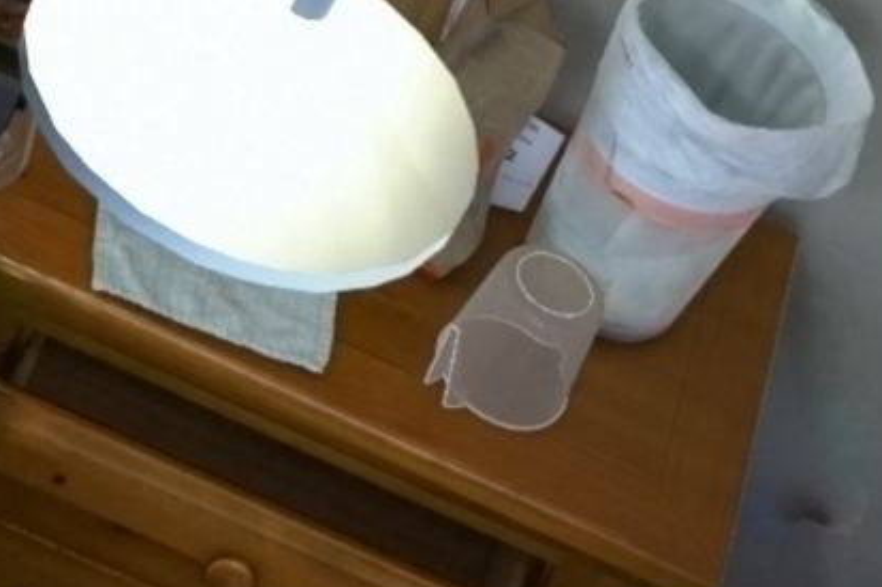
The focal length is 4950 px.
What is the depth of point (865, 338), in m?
4.862
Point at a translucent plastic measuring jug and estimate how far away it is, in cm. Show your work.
Location: (505, 361)
Edge pixels: (482, 417), (553, 249)
Apparent size = √((553 − 482)² + (417 − 249)²) = 182 px
True size ≈ 16.1 cm
Depth = focal length × true size ÷ apparent size = 4950 × 16.1 ÷ 182 = 437.9 cm
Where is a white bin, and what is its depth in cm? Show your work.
Location: (693, 67)
Edge pixels: (585, 108), (805, 200)
Apparent size = √((805 − 585)² + (200 − 108)²) = 238 px
True size ≈ 21.3 cm
Depth = focal length × true size ÷ apparent size = 4950 × 21.3 ÷ 238 = 443.0 cm
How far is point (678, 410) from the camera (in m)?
4.504
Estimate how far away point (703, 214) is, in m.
4.406
